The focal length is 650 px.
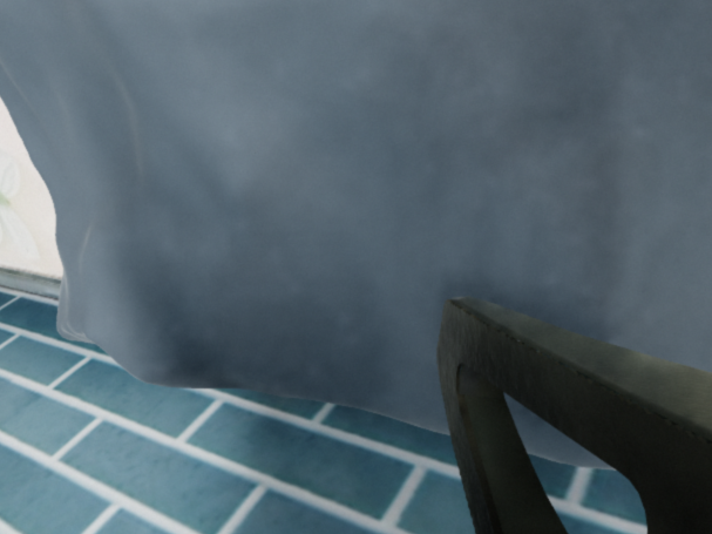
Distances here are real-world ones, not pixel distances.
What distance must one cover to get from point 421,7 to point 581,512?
22.3 centimetres

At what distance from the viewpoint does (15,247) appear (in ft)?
1.36

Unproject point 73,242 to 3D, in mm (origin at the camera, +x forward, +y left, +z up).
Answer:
(253, 116, 10)

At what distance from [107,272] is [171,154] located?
76mm

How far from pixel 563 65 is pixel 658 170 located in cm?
3.1

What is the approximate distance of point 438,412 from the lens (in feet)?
0.64

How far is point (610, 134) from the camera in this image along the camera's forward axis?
145mm

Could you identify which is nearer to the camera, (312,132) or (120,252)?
(312,132)

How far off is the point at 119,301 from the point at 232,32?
0.423 feet

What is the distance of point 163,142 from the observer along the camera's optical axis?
0.573 ft

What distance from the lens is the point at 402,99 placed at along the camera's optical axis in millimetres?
138

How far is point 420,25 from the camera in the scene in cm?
12.7

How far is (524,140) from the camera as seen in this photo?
0.14 m

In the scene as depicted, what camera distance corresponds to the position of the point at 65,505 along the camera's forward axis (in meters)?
0.32

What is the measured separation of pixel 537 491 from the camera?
9.8 centimetres

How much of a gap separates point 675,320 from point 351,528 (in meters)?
0.18

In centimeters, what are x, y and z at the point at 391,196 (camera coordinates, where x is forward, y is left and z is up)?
(15.9, -0.8, 1.7)

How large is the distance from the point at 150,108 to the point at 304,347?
90 millimetres

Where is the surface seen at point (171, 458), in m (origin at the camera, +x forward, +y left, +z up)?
(0.334, 0.097, -0.100)

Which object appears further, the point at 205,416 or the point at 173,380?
the point at 205,416

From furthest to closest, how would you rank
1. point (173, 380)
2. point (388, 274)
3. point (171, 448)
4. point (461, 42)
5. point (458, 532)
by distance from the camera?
1. point (171, 448)
2. point (458, 532)
3. point (173, 380)
4. point (388, 274)
5. point (461, 42)

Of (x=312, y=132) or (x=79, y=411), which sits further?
(x=79, y=411)

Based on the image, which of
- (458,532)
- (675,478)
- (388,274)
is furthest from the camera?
(458,532)
